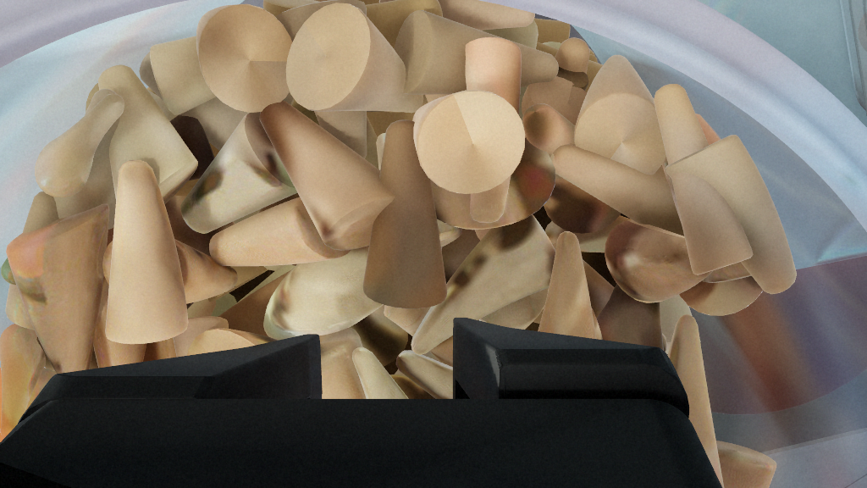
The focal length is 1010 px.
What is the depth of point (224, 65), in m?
0.21
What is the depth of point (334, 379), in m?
0.23
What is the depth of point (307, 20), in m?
0.21
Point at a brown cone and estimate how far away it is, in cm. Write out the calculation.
Position in the image: (407, 265)
Edges: (384, 143), (408, 309)
Apparent span = √((408 − 384)² + (309 − 143)²) = 168 px
Physical span ≈ 3.4 cm
Depth = focal length × physical span / apparent span = 1010 × 3.4 / 168 = 20.4 cm
